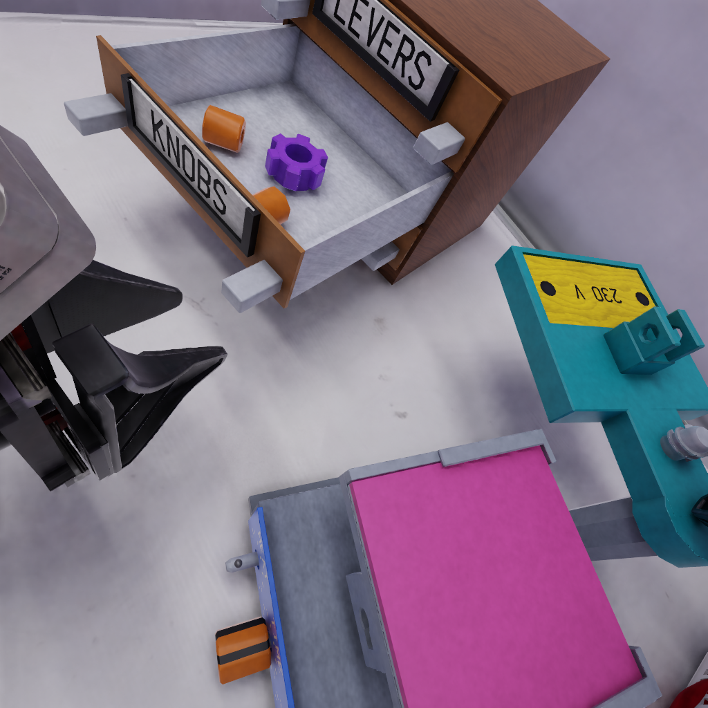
1. Depth ordering question: the chest at <393, 196> in front of the spot at <547, 453> relative to the camera?
No.
2. Give me the direct distance from the chest at <393, 196> to the heat press at <581, 363>. Use inches. Leave out the unit.
8.3
3. I'd like the distance from the camera to the control knob at <220, 128>. Use inches. Leave out the unit.
12.6
4. Tell me how far into the scene the star knob at <308, 166> sits, measured from the camera. Use inches. Leave out the unit.
12.9
5. Could you check which is nearer to the camera, the spot at <252, 623> or the spot at <329, 35>?
spot at <252, 623>
6. What's the depth of the heat press at <581, 363> in this frame? Use inches. Leave out the unit.
11.0
